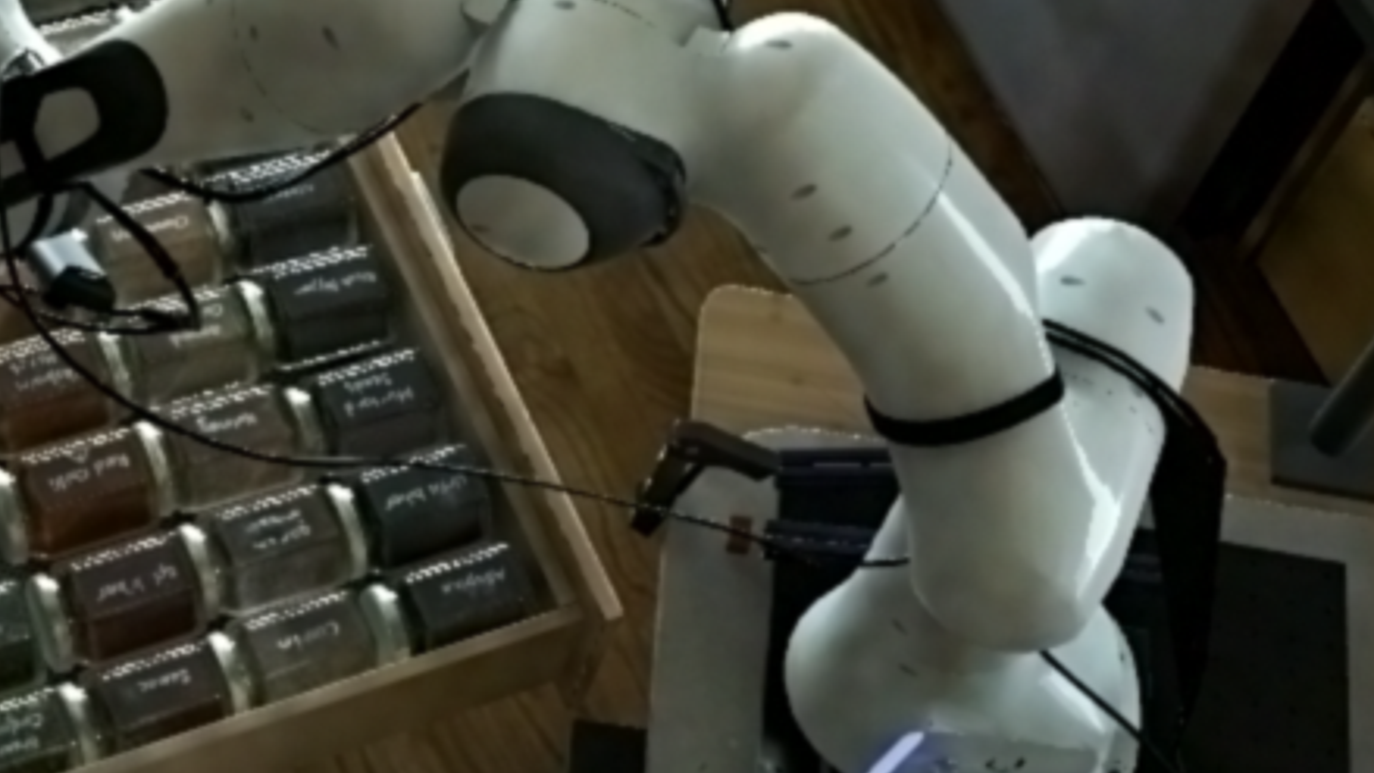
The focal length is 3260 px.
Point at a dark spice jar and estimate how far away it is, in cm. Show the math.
Pixel: (380, 402)
Endpoints: (316, 427), (441, 391)
Apparent size = sqrt((441 - 316)**2 + (427 - 391)**2) = 130 px
Real size ~ 8.7 cm
Distance from the camera = focal length * real size / apparent size = 3260 * 8.7 / 130 = 218.2 cm
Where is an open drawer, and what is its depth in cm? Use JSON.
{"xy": [342, 711], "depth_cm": 204.3}
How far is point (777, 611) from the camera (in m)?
2.07
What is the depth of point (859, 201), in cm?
156.5
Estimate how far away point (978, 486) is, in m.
1.64
